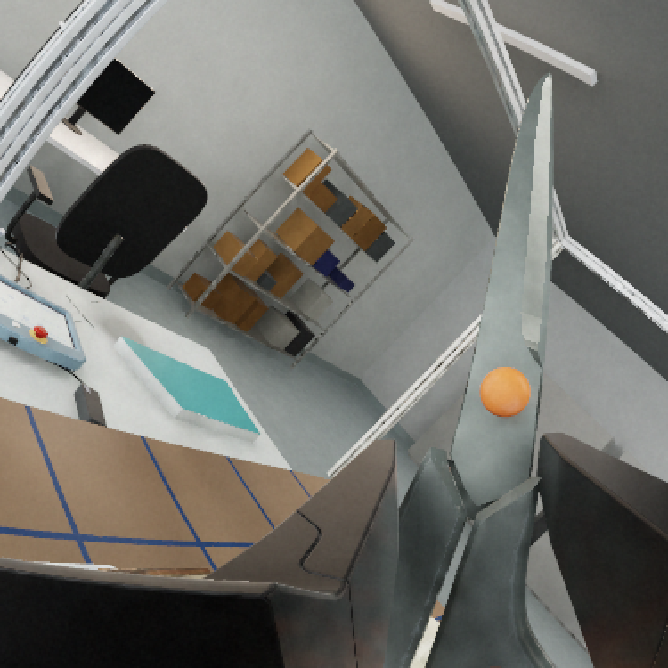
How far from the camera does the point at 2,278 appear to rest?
1111 millimetres

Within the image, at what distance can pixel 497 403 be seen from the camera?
0.107m

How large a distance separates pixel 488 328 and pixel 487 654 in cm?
6.3

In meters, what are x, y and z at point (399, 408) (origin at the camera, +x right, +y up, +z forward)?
(0.169, -0.192, 1.491)

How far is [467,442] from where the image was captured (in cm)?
10.8

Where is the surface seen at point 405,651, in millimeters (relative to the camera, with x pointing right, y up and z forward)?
(12, -58, 96)

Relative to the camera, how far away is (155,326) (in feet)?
5.557

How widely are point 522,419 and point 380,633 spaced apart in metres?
0.050

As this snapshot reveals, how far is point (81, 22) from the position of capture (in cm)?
48.7

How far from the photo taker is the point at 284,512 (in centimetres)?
115.6

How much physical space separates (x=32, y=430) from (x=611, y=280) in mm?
1273

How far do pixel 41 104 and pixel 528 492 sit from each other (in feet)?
1.979

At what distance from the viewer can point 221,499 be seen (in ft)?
3.319

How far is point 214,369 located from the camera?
5.888 feet
